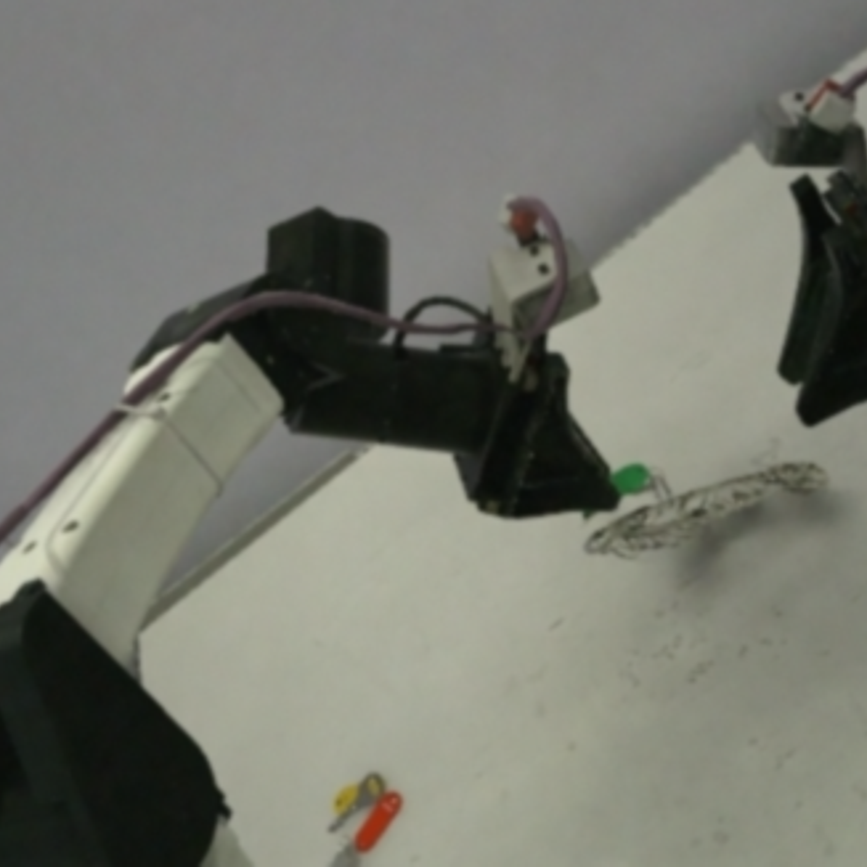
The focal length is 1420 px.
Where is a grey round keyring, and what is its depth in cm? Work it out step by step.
Position in the image: (772, 478)
Opposite edges: (586, 542), (781, 464)
Size in the image = sqrt((781 - 586)^2 + (542 - 464)^2) = 210 px
True size: about 13.9 cm
Distance = focal length * true size / size in the image = 1420 * 13.9 / 210 = 94.0 cm
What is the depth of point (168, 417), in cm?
64.9
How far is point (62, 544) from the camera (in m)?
0.585
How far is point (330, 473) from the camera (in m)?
1.403
